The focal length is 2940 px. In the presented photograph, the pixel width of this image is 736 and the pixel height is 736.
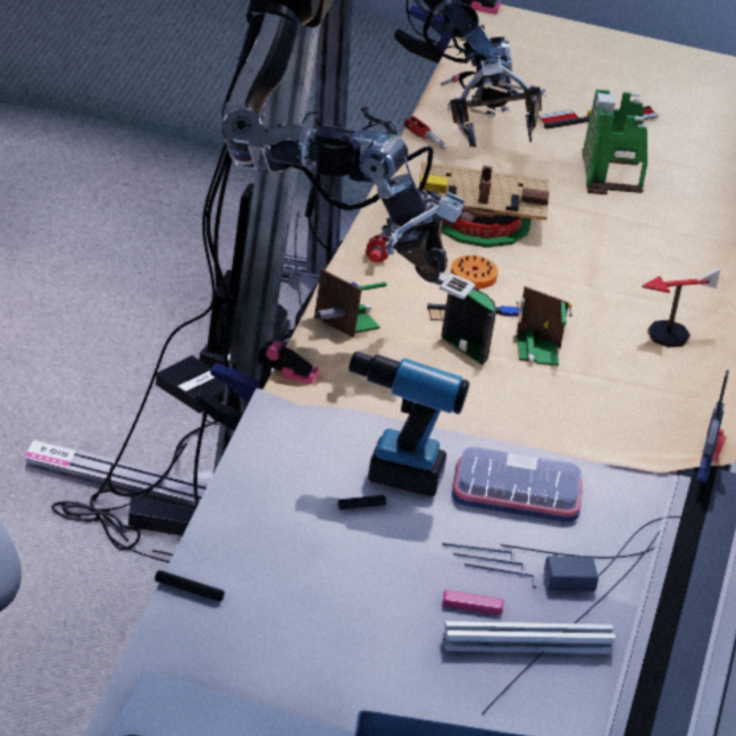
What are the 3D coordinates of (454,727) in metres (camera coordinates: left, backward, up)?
(-0.111, -3.746, -0.458)

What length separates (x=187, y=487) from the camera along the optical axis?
534.5cm

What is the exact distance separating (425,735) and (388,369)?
0.650m

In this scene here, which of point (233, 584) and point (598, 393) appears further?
point (598, 393)

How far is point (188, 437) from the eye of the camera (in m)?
5.517

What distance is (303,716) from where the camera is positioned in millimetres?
3887

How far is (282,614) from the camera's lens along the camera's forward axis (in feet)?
13.281

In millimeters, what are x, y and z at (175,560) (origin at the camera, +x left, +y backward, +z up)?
(270, -4115, -270)

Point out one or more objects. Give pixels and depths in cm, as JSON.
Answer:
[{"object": "storage case", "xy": [489, 471], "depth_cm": 430.2}, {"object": "drill", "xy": [417, 474], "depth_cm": 427.5}, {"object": "mill tower", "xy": [625, 147], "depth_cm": 500.9}, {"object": "mill cap", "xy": [477, 331], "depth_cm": 461.5}, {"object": "toy windmill annex", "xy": [540, 339], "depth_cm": 464.7}]

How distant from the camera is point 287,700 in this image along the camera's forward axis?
390.8 cm

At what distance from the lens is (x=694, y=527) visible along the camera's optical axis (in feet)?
14.152

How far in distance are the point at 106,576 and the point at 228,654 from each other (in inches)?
48.32

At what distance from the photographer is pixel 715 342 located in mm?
4710

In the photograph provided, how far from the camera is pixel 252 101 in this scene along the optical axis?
4484mm

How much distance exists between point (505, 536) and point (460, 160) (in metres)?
1.018

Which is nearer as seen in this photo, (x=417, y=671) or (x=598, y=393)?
(x=417, y=671)

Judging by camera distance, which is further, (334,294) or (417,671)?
(334,294)

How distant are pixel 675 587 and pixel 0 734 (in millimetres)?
1244
